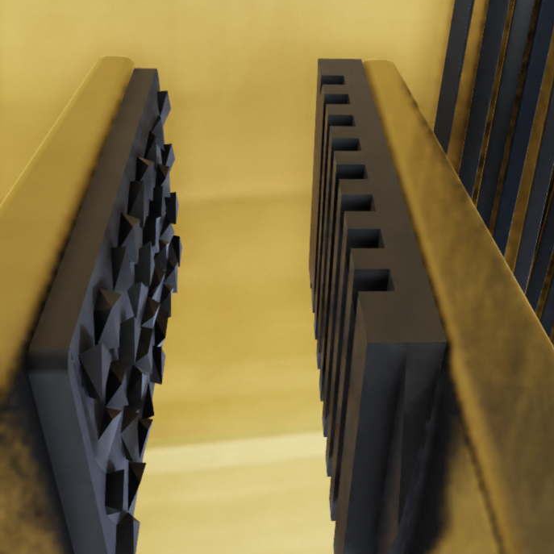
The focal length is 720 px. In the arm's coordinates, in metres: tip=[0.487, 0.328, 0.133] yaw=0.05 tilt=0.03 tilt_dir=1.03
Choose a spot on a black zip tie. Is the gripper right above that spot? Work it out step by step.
Black zip tie: at (549, 1)
Where the gripper would land: (248, 43)
Gap right in the picture ≈ 0.041 m
Gap up in the picture ≈ 0.009 m
Picture right, in the arm's axes = (cos(yaw), sin(yaw)) = (cos(0.05), sin(0.05)) = (0.999, 0.050)
Picture up, in the arm's axes = (-sin(yaw), cos(yaw)) = (-0.050, 0.999)
Move = gap right × picture right + gap up × picture up = 0.041 × (0.999, 0.050) + 0.009 × (-0.050, 0.999) = (0.041, 0.011) m
Target = tip + move = (0.487, 0.328) + (0.041, 0.011) = (0.528, 0.339) m
Length of the move = √(0.041² + 0.011²) = 0.042 m
Lined up (within 0.02 m)? 0.042 ≥ 0.02, so no
